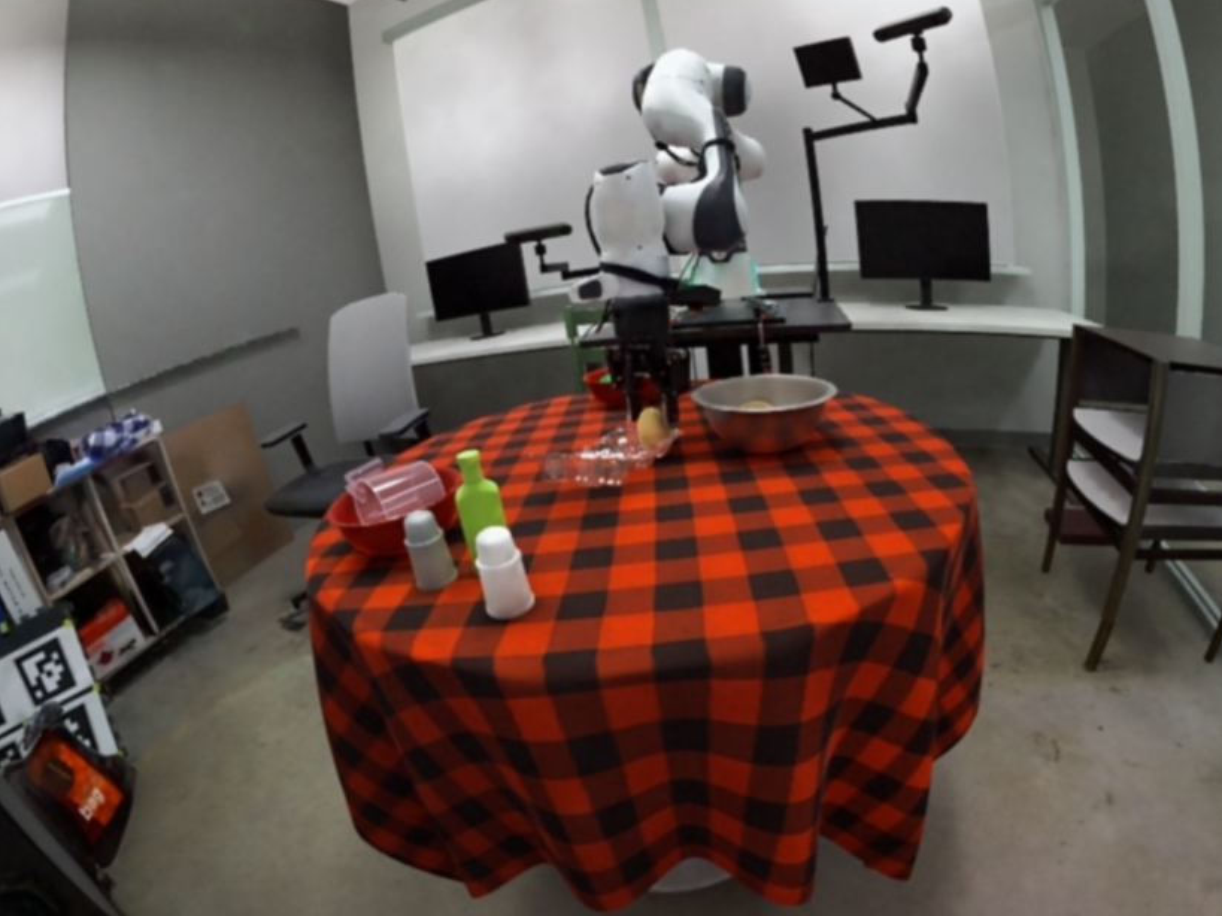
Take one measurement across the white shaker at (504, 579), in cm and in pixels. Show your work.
Real span ≈ 7.8 cm
Edge pixels: (492, 526), (513, 617)
Apparent span = √((513 - 492)² + (617 - 526)²) = 93 px
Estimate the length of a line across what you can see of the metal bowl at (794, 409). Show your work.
Real span ≈ 15.5 cm
Edge pixels: (704, 413), (823, 413)
Apparent span = 823 - 704 = 119 px
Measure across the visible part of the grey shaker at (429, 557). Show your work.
Real span ≈ 7.8 cm
Edge pixels: (413, 512), (440, 589)
Apparent span = √((440 - 413)² + (589 - 512)²) = 82 px
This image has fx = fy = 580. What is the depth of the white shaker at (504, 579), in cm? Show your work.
Depth = focal length × real span / apparent span = 580 × 7.8 / 93 = 48.6 cm
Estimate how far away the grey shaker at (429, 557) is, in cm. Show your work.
Depth = focal length × real span / apparent span = 580 × 7.8 / 82 = 55.2 cm
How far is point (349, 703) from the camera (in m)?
0.594
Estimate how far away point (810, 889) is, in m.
0.464
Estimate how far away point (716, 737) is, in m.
0.417
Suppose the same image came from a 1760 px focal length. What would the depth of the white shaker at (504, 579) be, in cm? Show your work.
Depth = focal length × real span / apparent span = 1760 × 7.8 / 93 = 147.6 cm
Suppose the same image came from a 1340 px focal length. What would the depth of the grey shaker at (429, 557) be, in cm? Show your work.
Depth = focal length × real span / apparent span = 1340 × 7.8 / 82 = 127.5 cm
